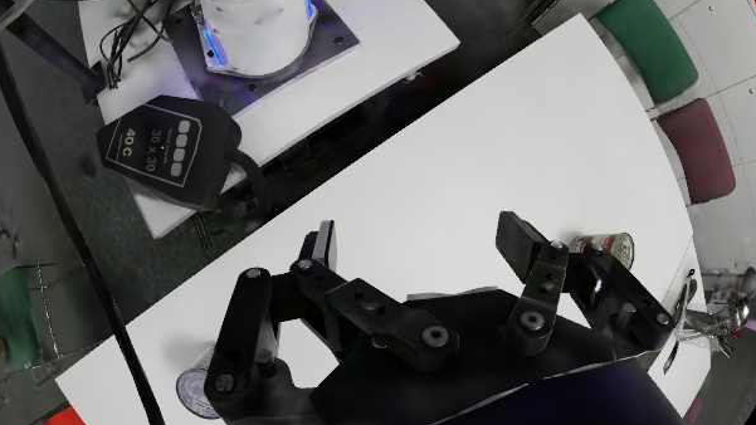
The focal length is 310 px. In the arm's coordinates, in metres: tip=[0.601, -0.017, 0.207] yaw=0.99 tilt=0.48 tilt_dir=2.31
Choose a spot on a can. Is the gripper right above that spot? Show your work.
Can: pixel (200, 366)
Where the gripper would land: (358, 227)
Gap right in the image ≈ -0.213 m
Gap up in the image ≈ -0.175 m
Image right, in the arm's axes = (cos(yaw), sin(yaw)) = (cos(0.99), sin(0.99)) = (0.549, 0.836)
Image up, in the arm's axes = (-sin(yaw), cos(yaw)) = (-0.836, 0.549)
Move = gap right × image right + gap up × image up = -0.213 × (0.549, 0.836) + (-0.175) × (-0.836, 0.549) = (0.029, -0.274) m
Goal = tip + move = (0.601, -0.017) + (0.029, -0.274) = (0.630, -0.291) m
Distance to move = √(0.029² + (-0.274)²) = 0.276 m
Lined up (within 0.02 m)? 0.276 ≥ 0.02, so no
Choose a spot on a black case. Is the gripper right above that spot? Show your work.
Black case: pixel (206, 145)
Where the gripper would land: (358, 227)
Gap right in the image ≈ -0.194 m
Gap up in the image ≈ 0.101 m
Image right, in the arm's axes = (cos(yaw), sin(yaw)) = (cos(0.99), sin(0.99)) = (0.549, 0.836)
Image up, in the arm's axes = (-sin(yaw), cos(yaw)) = (-0.836, 0.549)
Move = gap right × image right + gap up × image up = -0.194 × (0.549, 0.836) + 0.101 × (-0.836, 0.549) = (-0.191, -0.107) m
Goal = tip + move = (0.601, -0.017) + (-0.191, -0.107) = (0.410, -0.124) m
Distance to move = √((-0.191)² + (-0.107)²) = 0.219 m
Lined up (within 0.02 m)? 0.219 ≥ 0.02, so no
